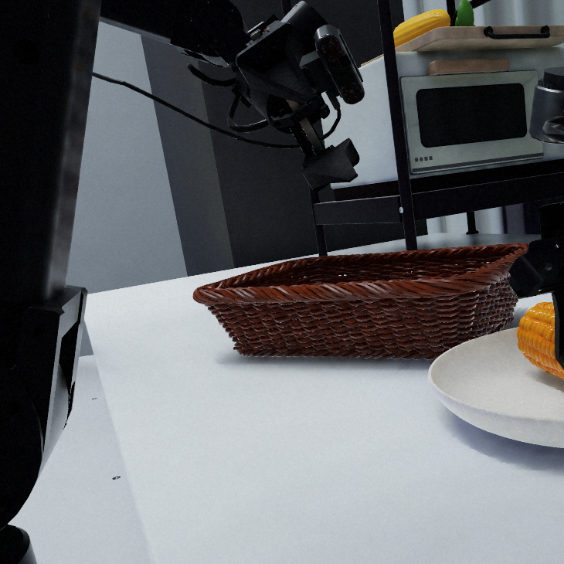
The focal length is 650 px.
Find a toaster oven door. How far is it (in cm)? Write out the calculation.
Position in the image: (484, 135)
Endpoints: (466, 59), (478, 166)
Apparent size = sqrt((478 - 466)^2 + (166 - 59)^2) = 108 px
True size ≈ 17.0 cm
Distance from the camera = focal length * true size / apparent size = 650 * 17.0 / 108 = 102.3 cm
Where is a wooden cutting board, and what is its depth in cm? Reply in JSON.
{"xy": [557, 37], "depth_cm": 106.8}
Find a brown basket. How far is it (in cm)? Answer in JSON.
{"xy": [396, 338], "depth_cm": 51.8}
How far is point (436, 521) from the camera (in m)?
0.275
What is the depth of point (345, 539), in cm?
27.1
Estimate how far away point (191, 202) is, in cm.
175.7
